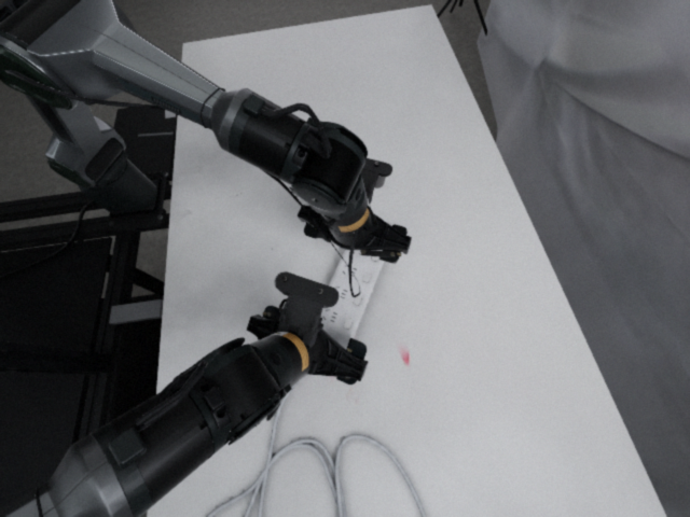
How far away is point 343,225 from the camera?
0.344 metres

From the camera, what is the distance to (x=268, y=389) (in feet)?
0.756

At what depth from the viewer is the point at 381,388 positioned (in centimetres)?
47.4

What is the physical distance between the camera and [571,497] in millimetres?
410

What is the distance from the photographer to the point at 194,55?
2.651ft

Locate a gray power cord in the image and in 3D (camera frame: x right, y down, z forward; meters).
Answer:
[294, 444], at (-0.074, 0.273, 0.445)

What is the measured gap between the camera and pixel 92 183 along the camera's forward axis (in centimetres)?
48.3

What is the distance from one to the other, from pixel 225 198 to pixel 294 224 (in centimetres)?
16.2

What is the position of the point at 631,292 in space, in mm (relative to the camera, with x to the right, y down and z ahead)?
(692, 82, 732)

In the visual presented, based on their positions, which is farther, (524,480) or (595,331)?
(595,331)

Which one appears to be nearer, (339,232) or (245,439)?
(339,232)

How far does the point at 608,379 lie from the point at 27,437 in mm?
1286

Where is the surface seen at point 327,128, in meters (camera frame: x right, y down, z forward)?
(-0.016, -0.114, 0.266)

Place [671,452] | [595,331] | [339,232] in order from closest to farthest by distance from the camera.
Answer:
[339,232] → [671,452] → [595,331]

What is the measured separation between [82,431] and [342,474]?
0.425m

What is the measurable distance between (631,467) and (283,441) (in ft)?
1.609

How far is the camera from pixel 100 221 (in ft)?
1.996

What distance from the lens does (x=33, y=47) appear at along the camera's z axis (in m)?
0.224
